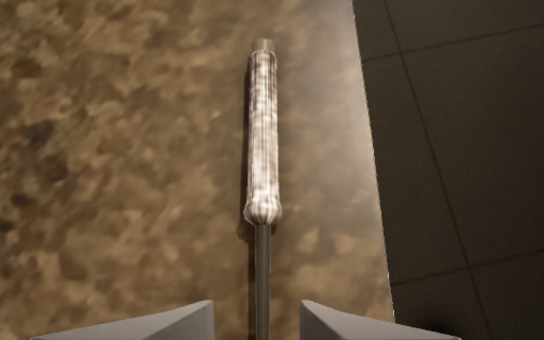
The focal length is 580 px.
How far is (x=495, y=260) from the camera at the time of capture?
1.11 metres

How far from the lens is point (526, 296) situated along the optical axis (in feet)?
3.56

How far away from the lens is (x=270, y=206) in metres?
0.20

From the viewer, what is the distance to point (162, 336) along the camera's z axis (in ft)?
0.33

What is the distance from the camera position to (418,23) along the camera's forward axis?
1252 mm

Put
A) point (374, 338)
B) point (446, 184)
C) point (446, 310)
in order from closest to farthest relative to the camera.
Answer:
1. point (374, 338)
2. point (446, 310)
3. point (446, 184)

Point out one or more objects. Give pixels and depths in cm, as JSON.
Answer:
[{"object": "screwdriver", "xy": [265, 189], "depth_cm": 20.2}]

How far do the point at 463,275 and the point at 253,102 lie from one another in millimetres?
982

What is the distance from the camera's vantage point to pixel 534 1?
4.158 ft

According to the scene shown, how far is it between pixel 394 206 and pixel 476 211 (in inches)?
6.23

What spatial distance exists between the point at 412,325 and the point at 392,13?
0.65 meters

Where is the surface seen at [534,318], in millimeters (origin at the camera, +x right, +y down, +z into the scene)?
(484, 273, 1075)

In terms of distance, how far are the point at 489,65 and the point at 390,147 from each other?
0.28 meters

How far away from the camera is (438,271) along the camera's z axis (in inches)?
43.30

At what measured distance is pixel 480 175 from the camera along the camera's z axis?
1154 millimetres

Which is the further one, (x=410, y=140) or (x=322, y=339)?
(x=410, y=140)

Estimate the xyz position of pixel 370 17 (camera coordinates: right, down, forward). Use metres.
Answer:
(0.211, -0.328, 1.256)

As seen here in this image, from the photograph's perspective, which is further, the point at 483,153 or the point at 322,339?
the point at 483,153
